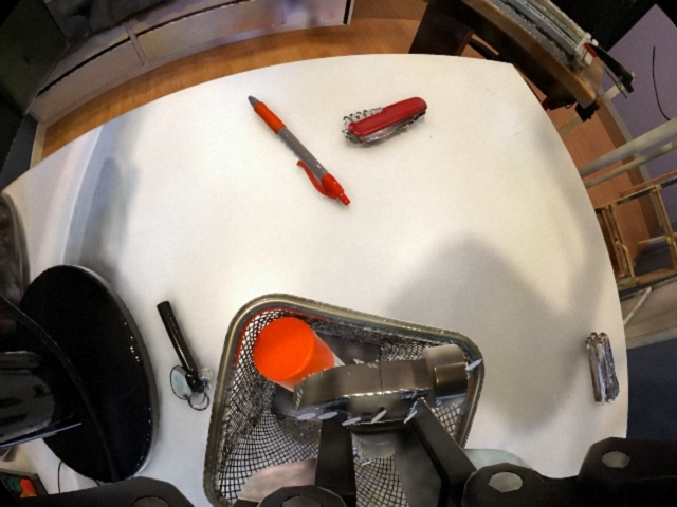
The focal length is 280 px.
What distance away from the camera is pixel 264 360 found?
10.0cm

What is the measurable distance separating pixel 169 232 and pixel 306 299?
167 millimetres

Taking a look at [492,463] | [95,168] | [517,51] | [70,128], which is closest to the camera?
[492,463]

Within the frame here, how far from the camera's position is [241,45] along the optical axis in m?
1.151

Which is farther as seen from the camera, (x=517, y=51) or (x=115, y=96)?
(x=115, y=96)

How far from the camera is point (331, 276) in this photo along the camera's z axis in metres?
0.207

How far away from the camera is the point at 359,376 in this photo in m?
0.046

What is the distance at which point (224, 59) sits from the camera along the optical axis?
1117mm

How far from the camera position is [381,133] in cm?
22.7

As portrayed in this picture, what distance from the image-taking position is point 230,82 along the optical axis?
236 mm

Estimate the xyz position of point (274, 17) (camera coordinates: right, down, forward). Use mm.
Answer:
(-339, -1251, 1087)

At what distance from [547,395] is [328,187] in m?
0.296

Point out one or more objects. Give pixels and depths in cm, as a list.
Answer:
- black cable (31,322): 10.5 cm
- mesh container (372,327): 9.3 cm
- red pocket knife (415,112): 23.2 cm
- hammer multitool (412,383): 4.4 cm

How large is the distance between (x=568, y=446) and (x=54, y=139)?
87.22 inches

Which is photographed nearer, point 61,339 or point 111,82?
point 61,339

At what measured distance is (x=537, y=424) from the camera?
7.76 inches

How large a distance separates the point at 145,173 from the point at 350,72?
0.229 meters

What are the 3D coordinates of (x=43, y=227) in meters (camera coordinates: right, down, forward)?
(-0.314, -0.028, 0.179)
